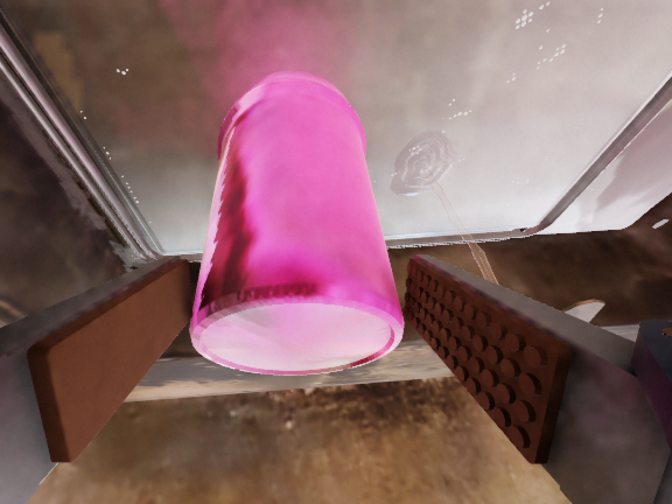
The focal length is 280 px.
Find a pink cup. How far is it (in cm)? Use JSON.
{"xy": [287, 258], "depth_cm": 8.2}
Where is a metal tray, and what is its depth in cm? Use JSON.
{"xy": [54, 138], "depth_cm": 21.5}
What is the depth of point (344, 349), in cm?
11.2
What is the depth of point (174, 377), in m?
0.314
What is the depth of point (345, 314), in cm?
8.7
